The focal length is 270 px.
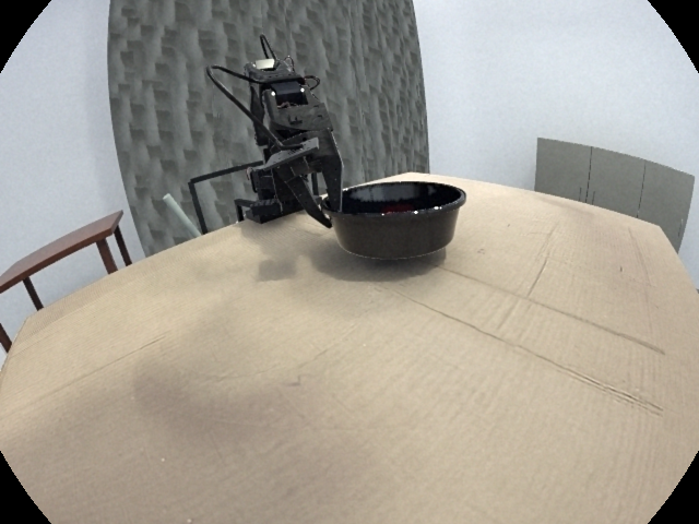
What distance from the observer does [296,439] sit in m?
0.110

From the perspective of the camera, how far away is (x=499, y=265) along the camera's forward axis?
23.4cm

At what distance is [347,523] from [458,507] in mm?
44

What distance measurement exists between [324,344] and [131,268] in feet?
1.164

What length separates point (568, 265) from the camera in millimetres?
217

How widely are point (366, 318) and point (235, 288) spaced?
133 millimetres

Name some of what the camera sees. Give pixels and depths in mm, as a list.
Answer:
- black round container (369, 224): 212 mm

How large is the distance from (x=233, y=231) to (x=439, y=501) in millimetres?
422

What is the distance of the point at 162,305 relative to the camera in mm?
227

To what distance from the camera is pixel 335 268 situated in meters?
0.263

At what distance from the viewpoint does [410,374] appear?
141 mm

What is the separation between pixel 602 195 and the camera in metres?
1.197

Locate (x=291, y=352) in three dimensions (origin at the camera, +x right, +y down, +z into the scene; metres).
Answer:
(-0.037, 0.058, 0.166)

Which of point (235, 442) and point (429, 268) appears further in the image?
point (429, 268)

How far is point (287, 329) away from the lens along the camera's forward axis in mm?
187

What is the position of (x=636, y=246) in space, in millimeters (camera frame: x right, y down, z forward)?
(401, -22, 230)

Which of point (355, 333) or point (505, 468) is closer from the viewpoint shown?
point (505, 468)

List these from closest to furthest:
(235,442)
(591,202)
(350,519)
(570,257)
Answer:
(350,519), (235,442), (570,257), (591,202)
